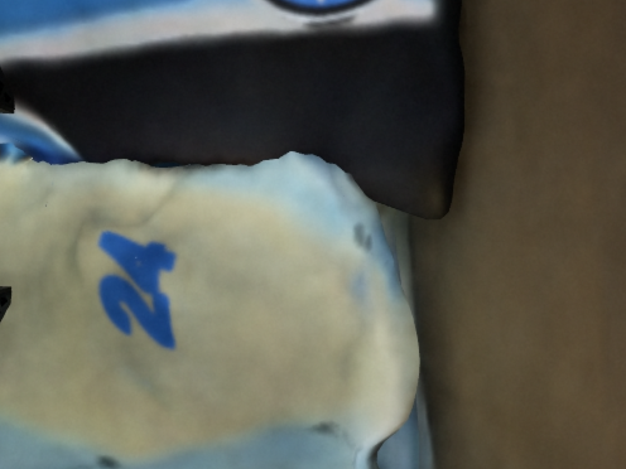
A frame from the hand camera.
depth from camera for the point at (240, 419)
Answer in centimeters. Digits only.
23.5

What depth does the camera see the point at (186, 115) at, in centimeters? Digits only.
23.3

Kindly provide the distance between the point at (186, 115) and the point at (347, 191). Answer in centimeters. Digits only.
5.7

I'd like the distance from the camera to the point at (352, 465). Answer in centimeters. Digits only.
25.1

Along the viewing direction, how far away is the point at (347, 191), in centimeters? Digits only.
25.0

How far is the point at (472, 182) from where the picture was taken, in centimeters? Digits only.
24.9

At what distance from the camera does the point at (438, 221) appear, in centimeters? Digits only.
27.9

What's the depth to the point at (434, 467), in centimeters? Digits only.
28.8

